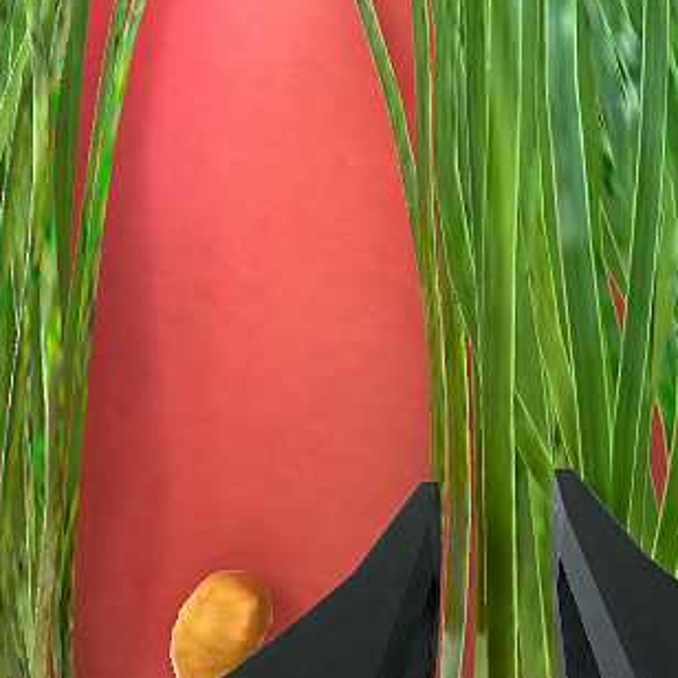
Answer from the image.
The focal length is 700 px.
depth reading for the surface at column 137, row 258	177 mm
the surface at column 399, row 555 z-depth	84 mm
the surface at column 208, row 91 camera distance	174 mm
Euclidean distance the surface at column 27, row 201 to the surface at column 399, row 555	125 mm
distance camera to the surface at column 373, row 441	162 mm
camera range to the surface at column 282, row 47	170 mm
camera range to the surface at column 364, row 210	164 mm
